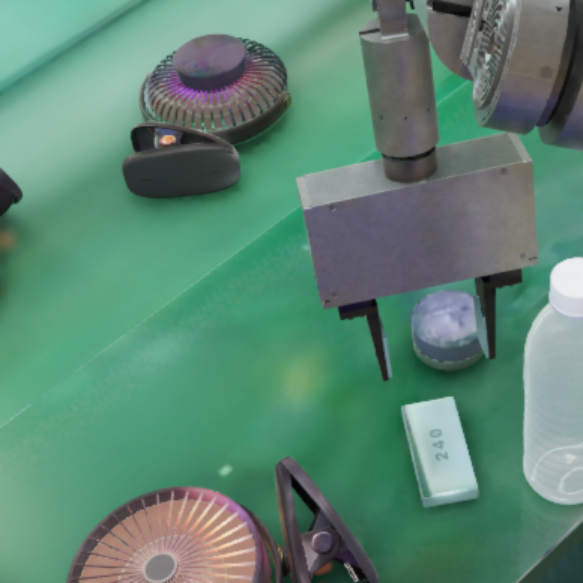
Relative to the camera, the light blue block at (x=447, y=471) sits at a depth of 95 centimeters.
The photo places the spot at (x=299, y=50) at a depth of 135 centimeters.
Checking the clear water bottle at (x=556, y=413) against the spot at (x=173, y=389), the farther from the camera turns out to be the spot at (x=173, y=389).
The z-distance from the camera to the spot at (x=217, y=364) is 107 centimeters.
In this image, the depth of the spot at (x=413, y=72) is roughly 77 centimeters.
